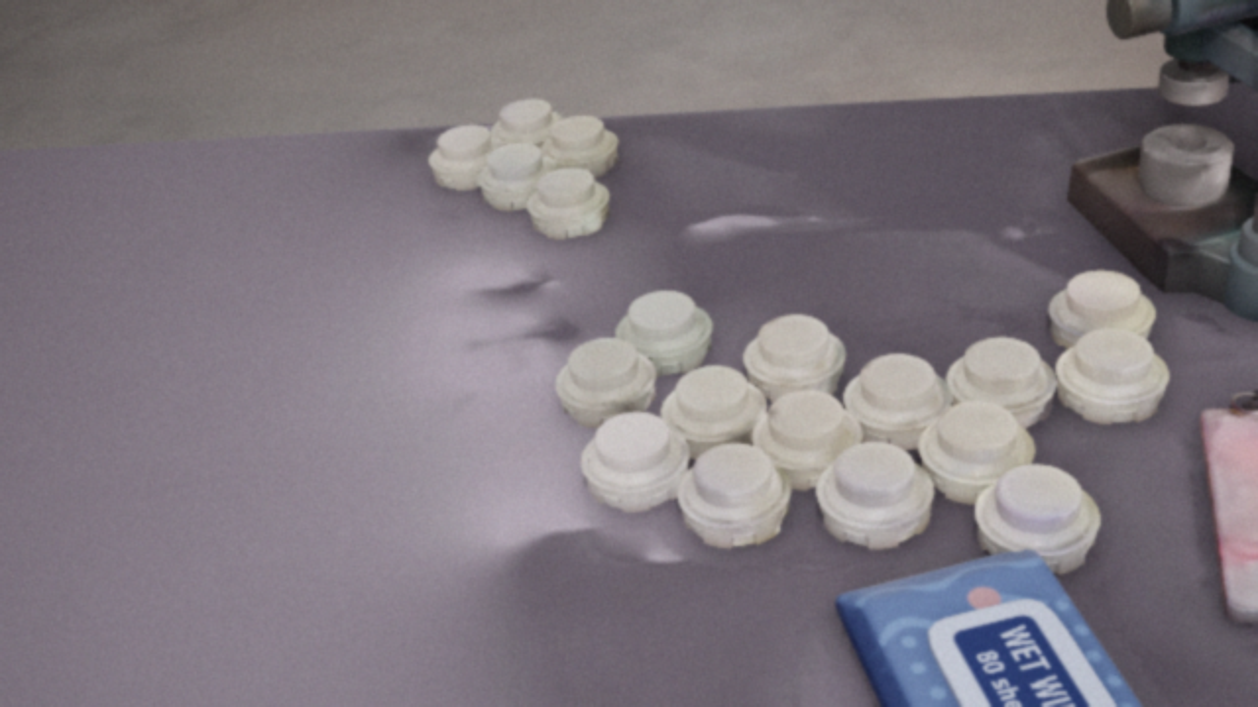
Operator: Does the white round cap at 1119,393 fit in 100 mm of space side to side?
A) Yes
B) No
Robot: A
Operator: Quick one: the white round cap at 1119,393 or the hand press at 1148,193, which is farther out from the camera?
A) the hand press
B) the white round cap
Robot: A
